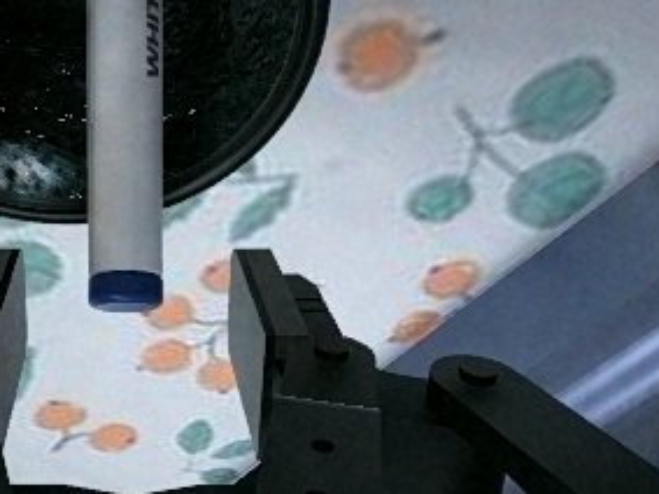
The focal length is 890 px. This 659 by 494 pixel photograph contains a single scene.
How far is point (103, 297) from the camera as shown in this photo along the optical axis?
0.504 feet

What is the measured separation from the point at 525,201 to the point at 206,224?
4.37 inches

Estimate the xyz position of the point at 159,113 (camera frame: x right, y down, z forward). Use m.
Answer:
(-0.032, -0.026, 0.167)

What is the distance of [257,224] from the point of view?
320 millimetres

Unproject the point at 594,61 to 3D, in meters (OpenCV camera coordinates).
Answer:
(0.077, -0.056, 0.296)

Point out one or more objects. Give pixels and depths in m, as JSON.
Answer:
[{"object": "marker", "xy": [138, 215], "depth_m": 0.158}]

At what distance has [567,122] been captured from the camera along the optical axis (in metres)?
0.31

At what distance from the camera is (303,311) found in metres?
0.15

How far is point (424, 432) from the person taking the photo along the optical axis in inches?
4.84

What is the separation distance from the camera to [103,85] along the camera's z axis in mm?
162

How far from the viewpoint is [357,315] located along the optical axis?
1.192ft

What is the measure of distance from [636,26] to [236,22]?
0.483 feet

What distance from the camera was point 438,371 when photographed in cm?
12.6
